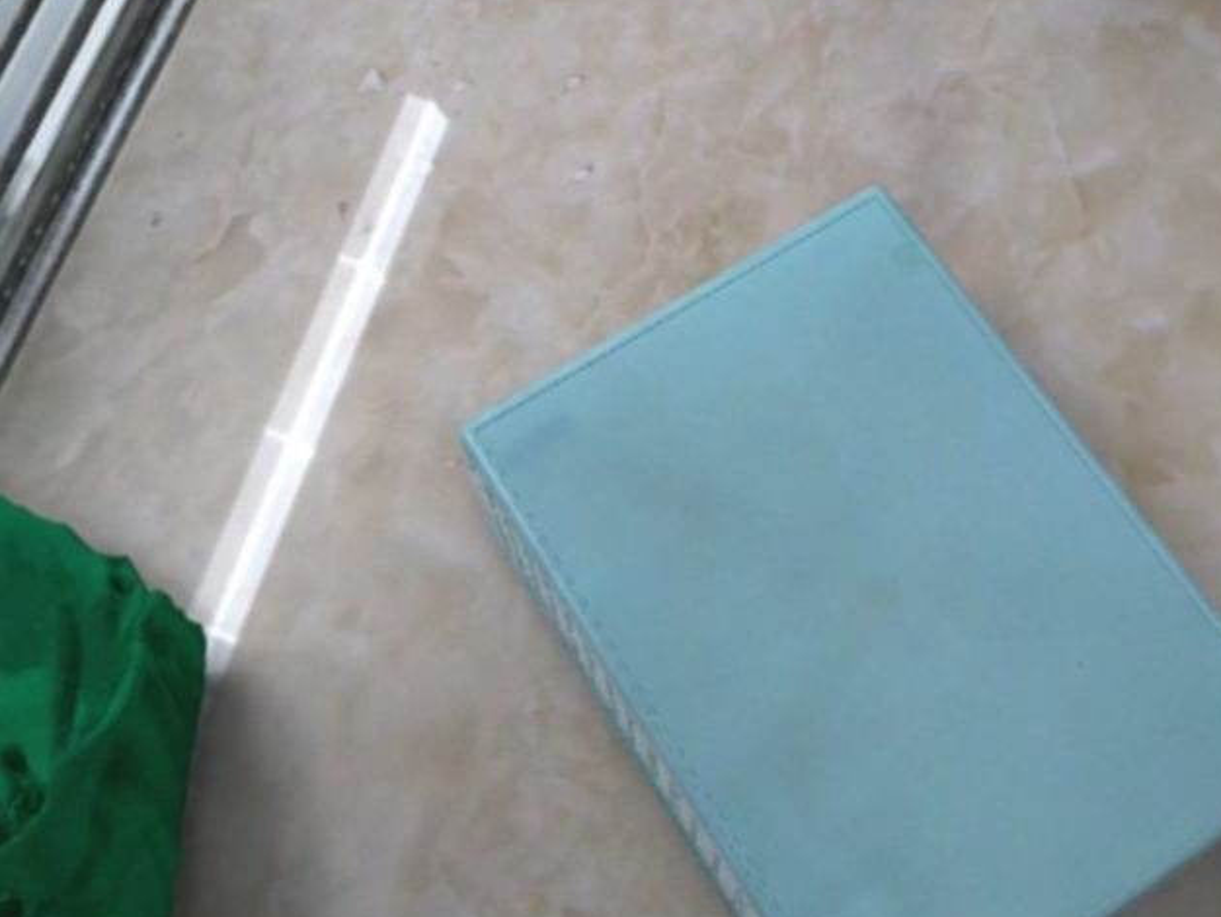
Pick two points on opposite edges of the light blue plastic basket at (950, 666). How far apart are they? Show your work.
Physical size ≈ 20.1 cm
Edge pixels: (643, 774), (1094, 453)
Size in the image = √((1094 − 643)² + (774 − 453)²) = 554 px
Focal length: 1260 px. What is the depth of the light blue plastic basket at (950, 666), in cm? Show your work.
Distance = focal length × physical size / size in the image = 1260 × 20.1 / 554 = 45.7 cm
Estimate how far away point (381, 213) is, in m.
0.588
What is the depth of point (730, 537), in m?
0.450
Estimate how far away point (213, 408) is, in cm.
56.0
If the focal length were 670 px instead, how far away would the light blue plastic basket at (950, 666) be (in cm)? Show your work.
Distance = focal length × physical size / size in the image = 670 × 20.1 / 554 = 24.3 cm
